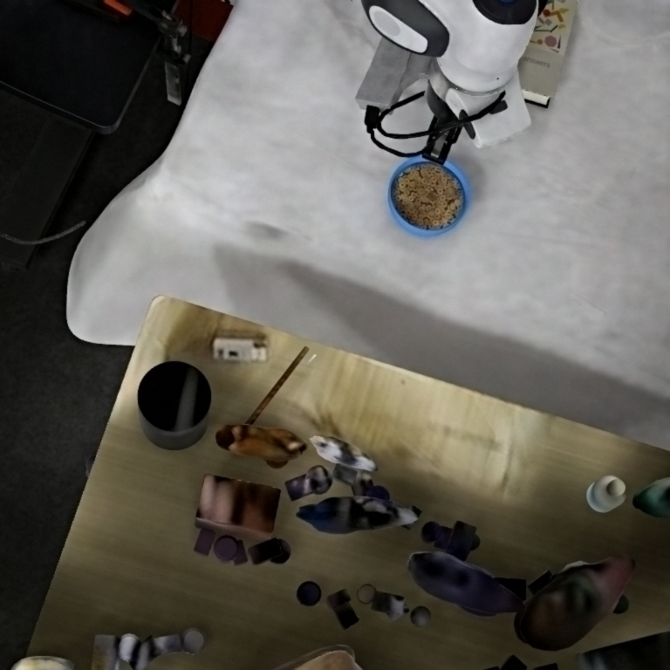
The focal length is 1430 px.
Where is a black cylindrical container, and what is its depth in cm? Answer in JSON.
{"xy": [170, 405], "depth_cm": 148.4}
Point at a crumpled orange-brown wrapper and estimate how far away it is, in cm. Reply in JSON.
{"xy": [271, 442], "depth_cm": 155.5}
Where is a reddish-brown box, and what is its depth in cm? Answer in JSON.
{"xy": [257, 502], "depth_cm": 149.9}
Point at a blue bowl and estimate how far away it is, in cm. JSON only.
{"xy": [415, 203], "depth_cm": 172.6}
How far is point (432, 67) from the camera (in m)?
1.510
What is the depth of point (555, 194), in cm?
177.5
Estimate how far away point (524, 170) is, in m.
1.786
